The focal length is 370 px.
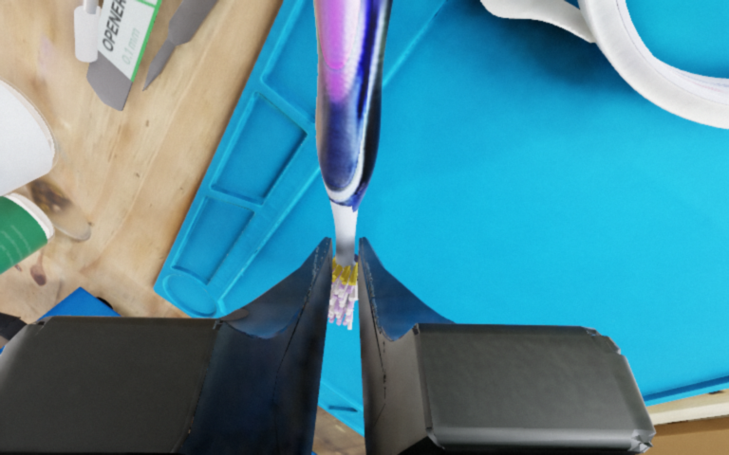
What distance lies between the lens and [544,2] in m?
0.099

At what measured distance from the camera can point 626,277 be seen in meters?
0.149

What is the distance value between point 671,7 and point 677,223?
7.1 centimetres

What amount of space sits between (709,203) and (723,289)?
40 mm

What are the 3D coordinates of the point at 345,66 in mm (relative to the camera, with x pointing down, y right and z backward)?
(-42, -5, -97)

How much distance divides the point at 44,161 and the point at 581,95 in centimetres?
26.3

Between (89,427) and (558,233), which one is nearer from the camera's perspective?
(89,427)

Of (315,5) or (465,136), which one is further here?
(465,136)

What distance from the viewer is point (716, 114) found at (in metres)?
0.089

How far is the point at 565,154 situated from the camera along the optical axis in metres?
0.129

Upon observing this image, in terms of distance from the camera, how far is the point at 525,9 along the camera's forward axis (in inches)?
3.81

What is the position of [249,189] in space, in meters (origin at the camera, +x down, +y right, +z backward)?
(-0.019, -0.058, -0.187)

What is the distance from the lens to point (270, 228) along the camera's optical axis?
0.195 m

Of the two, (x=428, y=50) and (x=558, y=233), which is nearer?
(x=428, y=50)

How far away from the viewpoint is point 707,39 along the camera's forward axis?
10.0 cm

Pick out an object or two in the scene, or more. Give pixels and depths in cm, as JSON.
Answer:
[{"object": "pry blade", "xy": [127, 23], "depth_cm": 14.9}]

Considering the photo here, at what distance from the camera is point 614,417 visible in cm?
3.1

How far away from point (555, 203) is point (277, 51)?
119mm
